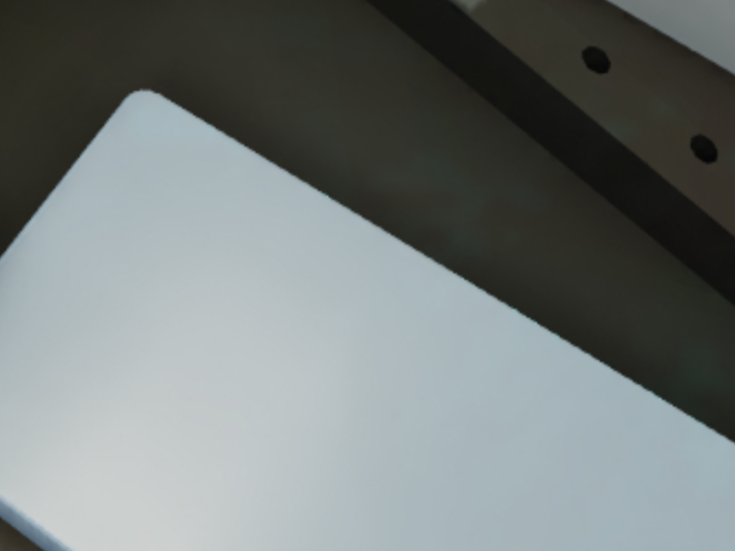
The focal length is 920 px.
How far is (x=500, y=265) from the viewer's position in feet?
0.553

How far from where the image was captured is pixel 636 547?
0.476 ft

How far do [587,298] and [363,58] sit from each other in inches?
2.32

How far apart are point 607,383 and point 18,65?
106mm

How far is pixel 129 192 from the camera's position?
0.129m

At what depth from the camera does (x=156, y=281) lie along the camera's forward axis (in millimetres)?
126

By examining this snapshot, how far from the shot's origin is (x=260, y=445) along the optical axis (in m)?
0.124

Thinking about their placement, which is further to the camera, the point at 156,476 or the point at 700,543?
the point at 700,543

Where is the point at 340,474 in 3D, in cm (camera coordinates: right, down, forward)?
(-0.4, 2.7, 12.8)

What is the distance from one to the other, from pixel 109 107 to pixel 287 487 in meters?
0.067

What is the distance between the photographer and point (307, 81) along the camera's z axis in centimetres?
16.5

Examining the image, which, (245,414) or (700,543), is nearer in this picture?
(245,414)

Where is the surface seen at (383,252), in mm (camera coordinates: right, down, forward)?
(2, -4, 144)

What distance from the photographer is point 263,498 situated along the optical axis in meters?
0.122

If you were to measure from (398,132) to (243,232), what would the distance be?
0.152 ft

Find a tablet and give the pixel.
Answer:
(243,421)

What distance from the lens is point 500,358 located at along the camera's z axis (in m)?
0.147
